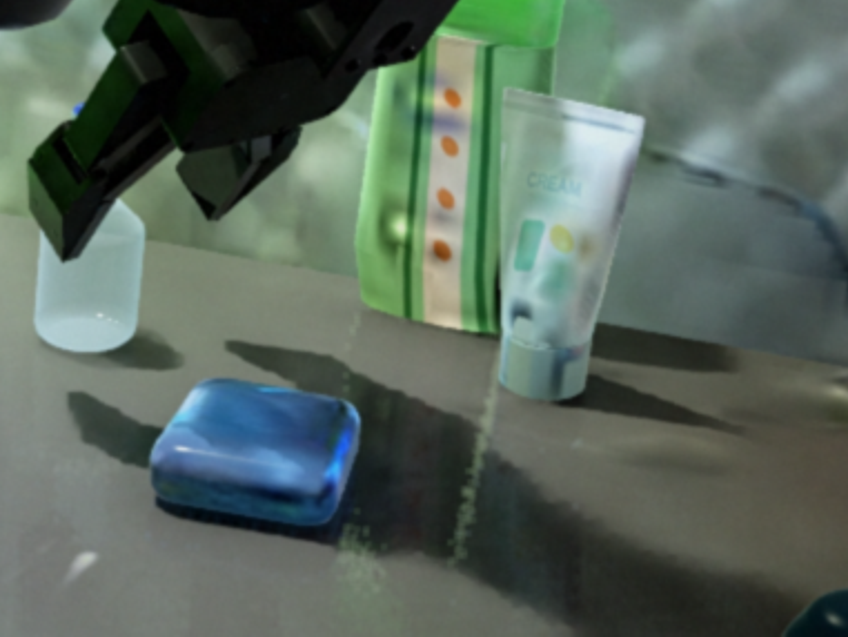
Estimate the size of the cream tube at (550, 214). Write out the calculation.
Real size: about 9.5 cm
Opposite edges: (522, 342), (575, 102)
Apparent size = sqrt((575 - 522)^2 + (342 - 102)^2) = 246 px
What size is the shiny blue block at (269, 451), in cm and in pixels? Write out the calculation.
Real size: about 6.7 cm
Opposite edges: (162, 433), (351, 466)
Apparent size = sqrt((351 - 162)^2 + (466 - 433)^2) = 192 px
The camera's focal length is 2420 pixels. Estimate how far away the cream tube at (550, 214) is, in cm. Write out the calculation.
Distance from the camera = focal length * real size / apparent size = 2420 * 9.5 / 246 = 93.5 cm
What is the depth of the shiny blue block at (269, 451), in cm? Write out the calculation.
Distance from the camera = focal length * real size / apparent size = 2420 * 6.7 / 192 = 84.4 cm
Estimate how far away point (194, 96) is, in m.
0.815
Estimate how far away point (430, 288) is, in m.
0.983
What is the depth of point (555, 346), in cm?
92.2
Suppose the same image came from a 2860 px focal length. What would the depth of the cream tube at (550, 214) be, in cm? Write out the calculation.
Distance from the camera = focal length * real size / apparent size = 2860 * 9.5 / 246 = 110.4 cm
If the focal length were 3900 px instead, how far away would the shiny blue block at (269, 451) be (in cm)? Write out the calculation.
Distance from the camera = focal length * real size / apparent size = 3900 * 6.7 / 192 = 136.1 cm
